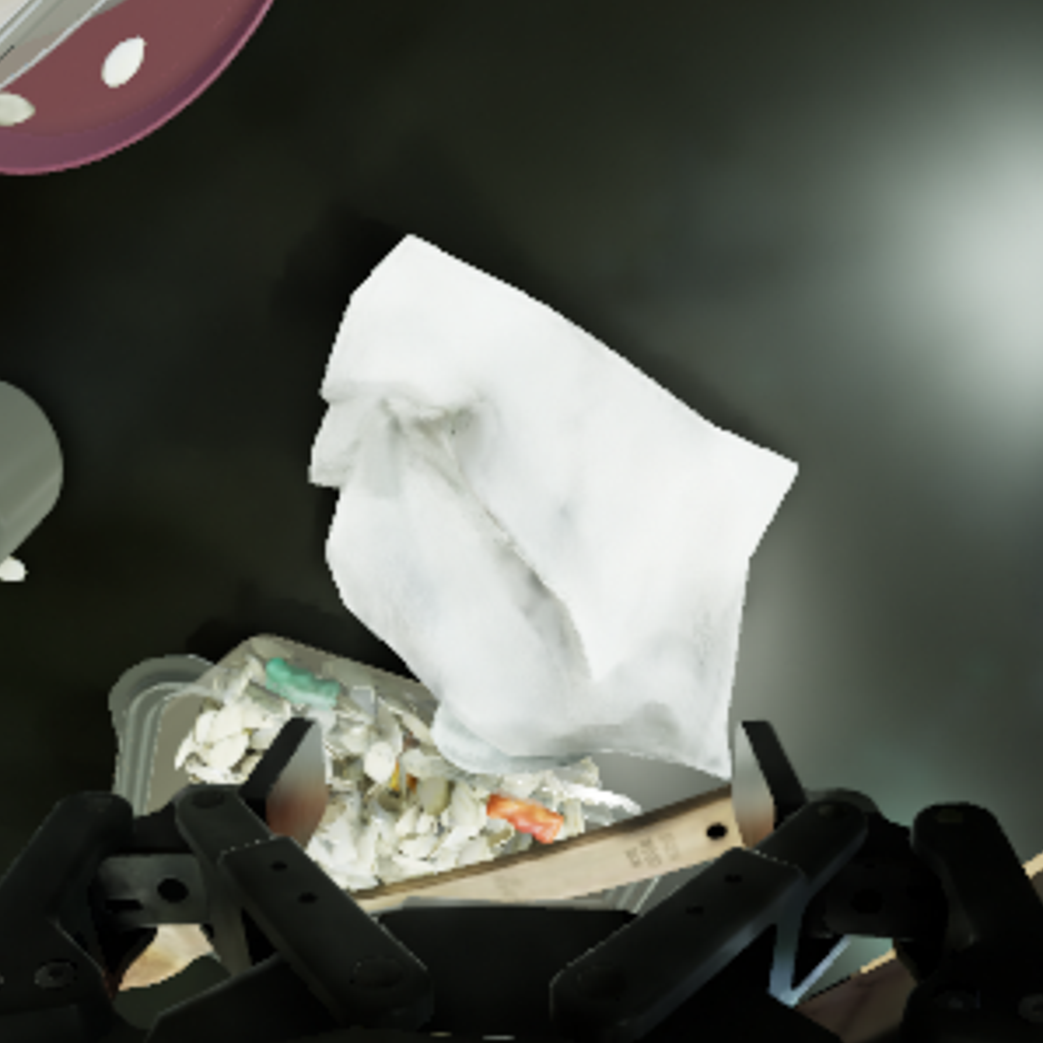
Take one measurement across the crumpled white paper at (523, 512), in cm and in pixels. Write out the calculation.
Actual size: about 14.6 cm
Edges: (311, 466), (748, 562)
Size in pixels = sqrt((748 - 311)^2 + (562 - 466)^2) = 447 px
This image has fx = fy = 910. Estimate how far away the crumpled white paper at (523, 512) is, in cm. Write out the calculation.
Depth = focal length * actual size / size in pixels = 910 * 14.6 / 447 = 29.7 cm
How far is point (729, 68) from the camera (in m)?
0.256
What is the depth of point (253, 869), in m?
0.106
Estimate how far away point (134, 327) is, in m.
0.280
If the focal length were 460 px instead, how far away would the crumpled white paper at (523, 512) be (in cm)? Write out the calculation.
Depth = focal length * actual size / size in pixels = 460 * 14.6 / 447 = 15.0 cm
